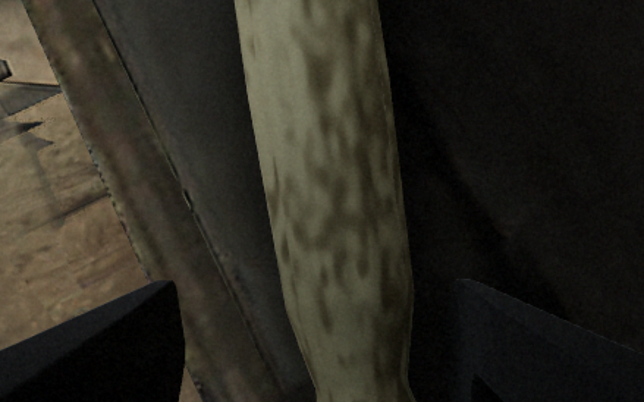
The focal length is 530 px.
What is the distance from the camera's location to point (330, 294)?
0.068 metres

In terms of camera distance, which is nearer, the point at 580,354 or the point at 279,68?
the point at 580,354

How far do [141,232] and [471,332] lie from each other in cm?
7.9

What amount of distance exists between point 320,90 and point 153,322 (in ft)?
0.123

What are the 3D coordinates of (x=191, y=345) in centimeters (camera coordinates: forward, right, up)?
(11.3, -2.9, -3.2)

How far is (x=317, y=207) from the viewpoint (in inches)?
2.78

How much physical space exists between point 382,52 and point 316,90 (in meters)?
0.015

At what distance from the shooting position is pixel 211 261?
4.64 inches

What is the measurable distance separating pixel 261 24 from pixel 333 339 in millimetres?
45

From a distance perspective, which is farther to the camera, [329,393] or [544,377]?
[329,393]

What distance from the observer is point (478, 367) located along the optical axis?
0.209 feet

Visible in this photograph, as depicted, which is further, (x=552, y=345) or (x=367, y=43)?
(x=367, y=43)

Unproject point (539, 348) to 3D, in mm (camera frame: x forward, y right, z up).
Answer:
(49, 20, -14)

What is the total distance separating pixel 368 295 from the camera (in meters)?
0.068

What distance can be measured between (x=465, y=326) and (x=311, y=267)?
0.022 m

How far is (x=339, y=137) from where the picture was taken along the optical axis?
0.072 meters

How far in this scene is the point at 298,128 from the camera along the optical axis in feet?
0.241

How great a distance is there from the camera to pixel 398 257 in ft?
0.236

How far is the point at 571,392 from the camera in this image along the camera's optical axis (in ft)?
0.141

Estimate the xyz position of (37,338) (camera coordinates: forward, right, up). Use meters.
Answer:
(0.048, -0.027, -0.013)

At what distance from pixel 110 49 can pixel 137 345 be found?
91 mm
